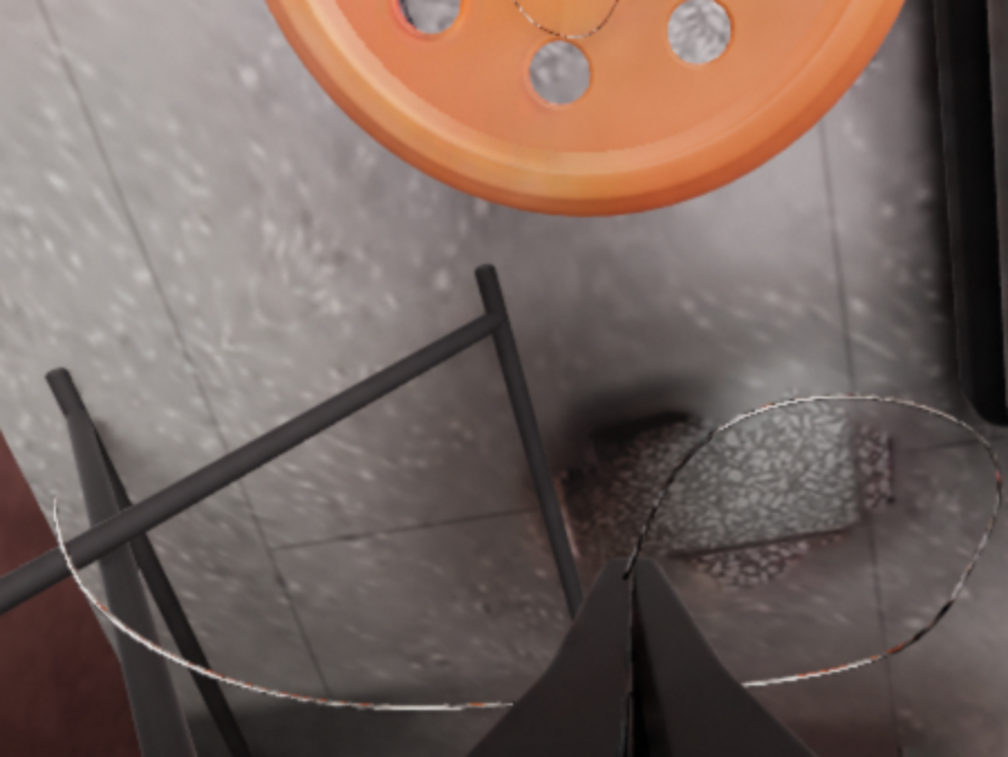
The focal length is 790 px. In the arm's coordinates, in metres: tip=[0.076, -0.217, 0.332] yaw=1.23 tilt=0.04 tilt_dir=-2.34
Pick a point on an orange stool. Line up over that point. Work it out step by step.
Orange stool: at (462, 92)
Going straight down, the gripper lands at: (640, 194)
Gap right in the image ≈ -0.076 m
Gap up in the image ≈ 0.042 m
Image right, in the arm's axes = (cos(yaw), sin(yaw)) = (cos(1.23), sin(1.23)) = (0.334, 0.942)
Image up, in the arm's axes = (-sin(yaw), cos(yaw)) = (-0.942, 0.334)
Move = gap right × image right + gap up × image up = -0.076 × (0.334, 0.942) + 0.042 × (-0.942, 0.334) = (-0.065, -0.058) m
Target = tip + move = (0.076, -0.217) + (-0.065, -0.058) = (0.011, -0.275) m
Distance to move = √((-0.065)² + (-0.058)²) = 0.087 m
Lined up before moving (within 0.02 m)? 0.087 ≥ 0.02, so no
